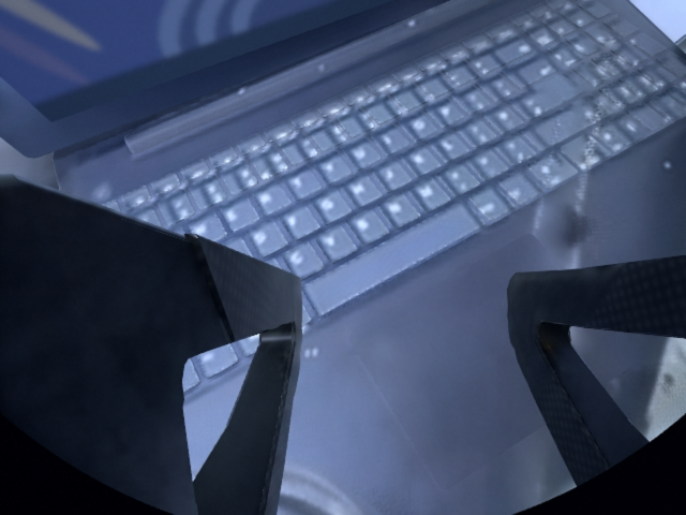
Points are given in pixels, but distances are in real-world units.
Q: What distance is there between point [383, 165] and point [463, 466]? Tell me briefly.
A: About 14.6 centimetres, straight-line.
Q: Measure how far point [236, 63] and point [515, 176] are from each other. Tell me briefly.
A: Best guess: 16.5 centimetres.
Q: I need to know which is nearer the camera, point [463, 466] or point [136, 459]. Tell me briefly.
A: The closer one is point [136, 459].
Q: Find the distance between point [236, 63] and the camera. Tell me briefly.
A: Depth: 21.9 centimetres.
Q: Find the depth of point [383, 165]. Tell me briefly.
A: It's about 20.8 centimetres away.
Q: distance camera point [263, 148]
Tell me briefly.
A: Looks like 21.5 centimetres.
